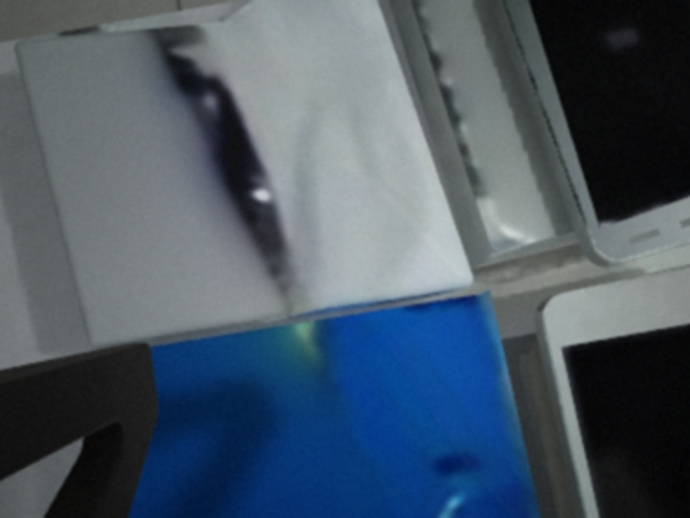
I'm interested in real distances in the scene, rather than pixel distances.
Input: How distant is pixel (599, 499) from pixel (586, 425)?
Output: 21 millimetres
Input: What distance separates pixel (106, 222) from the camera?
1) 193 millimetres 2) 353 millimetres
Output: 1
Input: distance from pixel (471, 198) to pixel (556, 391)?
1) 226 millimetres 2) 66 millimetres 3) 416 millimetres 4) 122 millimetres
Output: 2
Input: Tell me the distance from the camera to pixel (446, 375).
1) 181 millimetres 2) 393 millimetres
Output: 1
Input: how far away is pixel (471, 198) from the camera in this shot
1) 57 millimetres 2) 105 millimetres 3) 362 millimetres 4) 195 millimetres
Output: 4
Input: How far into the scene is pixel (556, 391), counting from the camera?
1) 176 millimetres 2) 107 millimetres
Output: 1
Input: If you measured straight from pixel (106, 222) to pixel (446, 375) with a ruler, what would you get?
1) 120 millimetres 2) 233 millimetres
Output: 1
